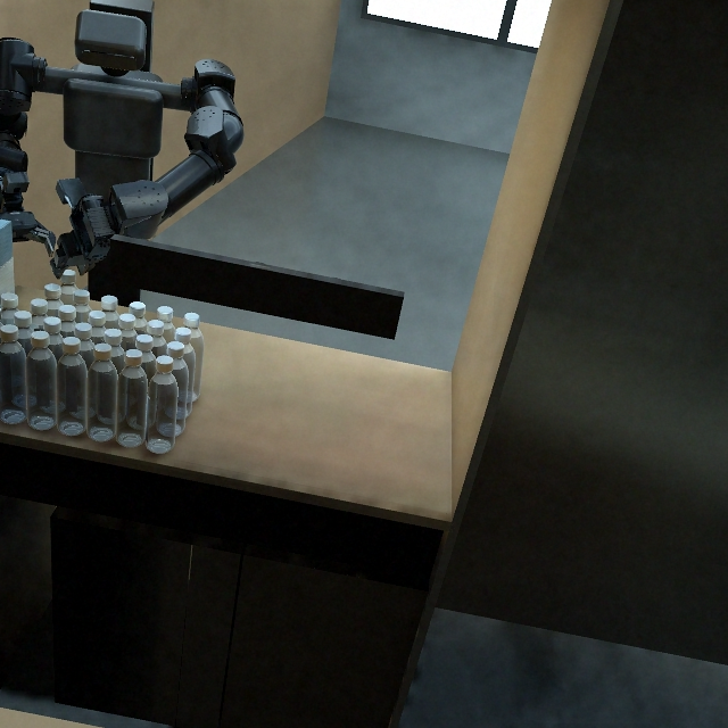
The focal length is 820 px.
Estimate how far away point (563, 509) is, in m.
2.268
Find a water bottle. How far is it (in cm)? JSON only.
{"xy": [106, 391], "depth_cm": 154.5}
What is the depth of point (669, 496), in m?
2.214
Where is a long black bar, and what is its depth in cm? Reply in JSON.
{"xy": [240, 275], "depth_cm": 138.1}
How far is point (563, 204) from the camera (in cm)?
184.4
